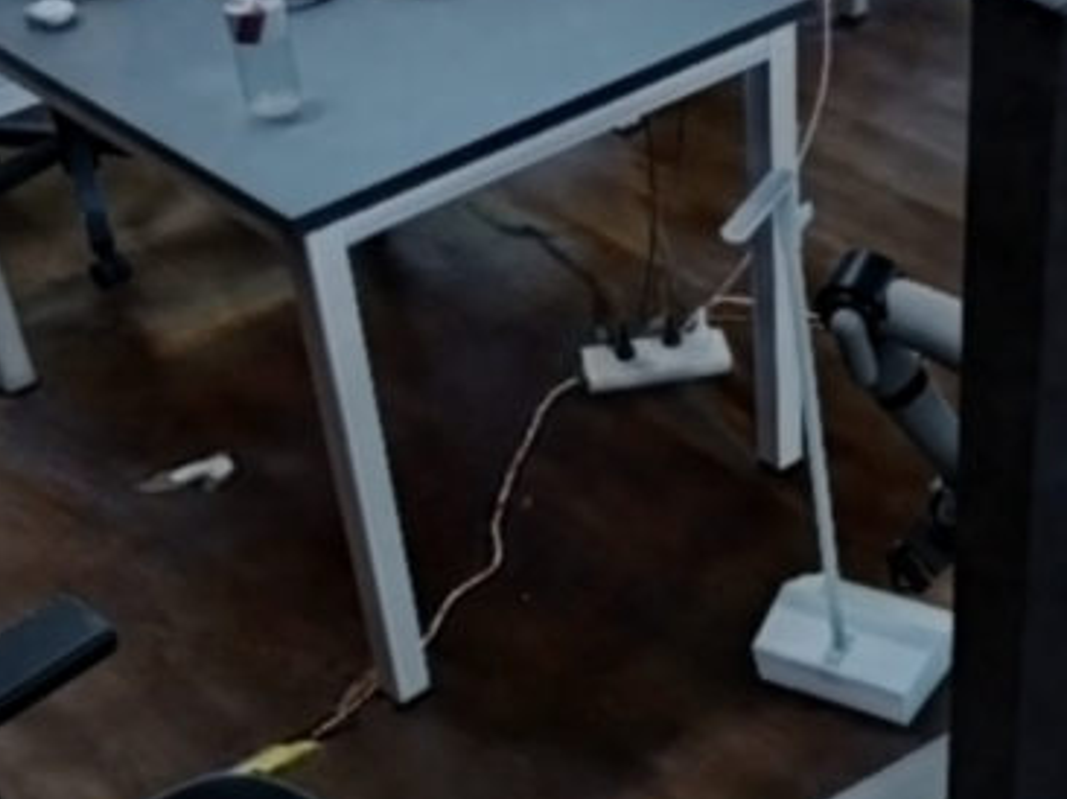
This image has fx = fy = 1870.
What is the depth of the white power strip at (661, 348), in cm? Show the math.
Physical size ≈ 25.0 cm
Opposite edges: (580, 360), (725, 339)
Size in the image = √((725 − 580)² + (360 − 339)²) = 147 px
Distance from the camera = focal length × physical size ÷ size in the image = 1870 × 25.0 ÷ 147 = 318.0 cm
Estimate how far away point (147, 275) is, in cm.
350.8
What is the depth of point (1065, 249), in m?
1.489
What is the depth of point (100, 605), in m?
2.755
